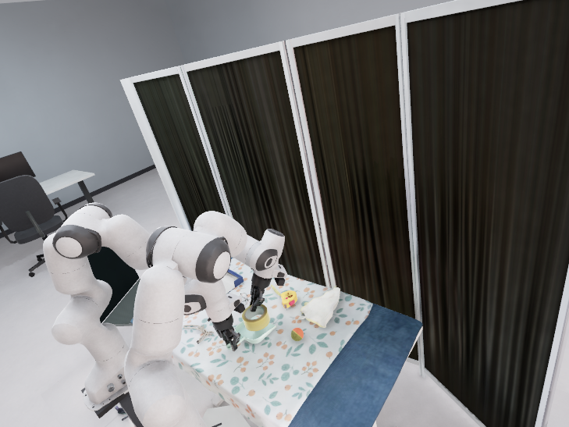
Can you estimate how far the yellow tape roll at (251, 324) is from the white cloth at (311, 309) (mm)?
256 millimeters.

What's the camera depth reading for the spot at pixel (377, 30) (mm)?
1126 millimeters.

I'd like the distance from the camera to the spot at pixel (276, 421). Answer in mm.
1036 millimeters.

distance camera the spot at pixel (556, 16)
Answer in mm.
715 millimeters.

